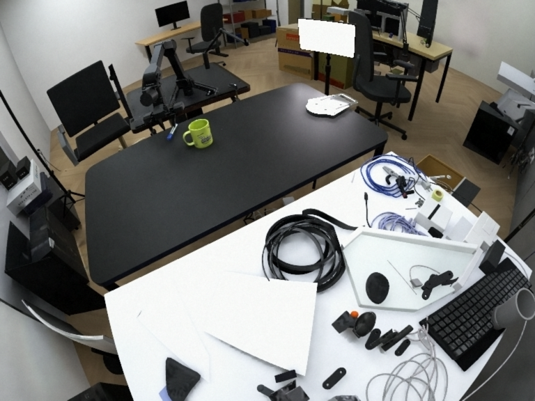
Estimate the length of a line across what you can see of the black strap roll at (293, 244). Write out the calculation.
True size: about 23.0 cm
Endpoints: (266, 236), (344, 261)
Size in pixels = sqrt((344 - 266)^2 + (261 - 236)^2) = 82 px
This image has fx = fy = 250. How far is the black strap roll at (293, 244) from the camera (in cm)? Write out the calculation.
Distance from the camera = focal length * true size / size in pixels = 250 * 23.0 / 82 = 70.1 cm
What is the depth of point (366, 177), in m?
0.891
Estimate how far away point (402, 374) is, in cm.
45.8
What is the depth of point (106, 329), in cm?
121.2
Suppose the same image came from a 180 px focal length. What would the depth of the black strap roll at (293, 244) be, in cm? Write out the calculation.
Distance from the camera = focal length * true size / size in pixels = 180 * 23.0 / 82 = 50.5 cm
